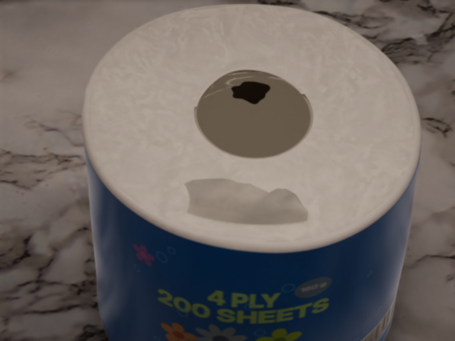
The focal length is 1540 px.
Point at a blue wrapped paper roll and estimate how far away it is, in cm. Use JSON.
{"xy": [203, 144], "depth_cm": 50.4}
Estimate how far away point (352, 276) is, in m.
0.51
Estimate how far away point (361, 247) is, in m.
0.49
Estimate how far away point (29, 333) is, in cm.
57.4
